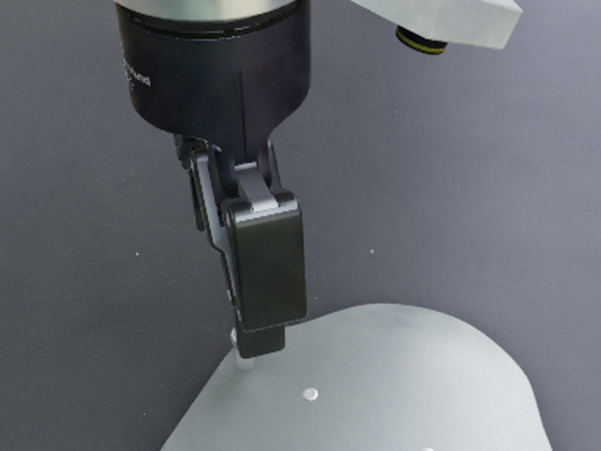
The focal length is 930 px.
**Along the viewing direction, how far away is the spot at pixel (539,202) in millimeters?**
632 mm

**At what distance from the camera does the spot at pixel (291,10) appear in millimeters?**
338 mm

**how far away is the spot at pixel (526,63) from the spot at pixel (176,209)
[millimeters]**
318 mm

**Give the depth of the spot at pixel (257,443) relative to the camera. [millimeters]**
469 mm

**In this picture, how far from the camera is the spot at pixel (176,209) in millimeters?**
633 mm

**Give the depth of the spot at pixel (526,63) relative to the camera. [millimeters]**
759 mm

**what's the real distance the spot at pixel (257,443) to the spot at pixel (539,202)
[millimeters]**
274 mm

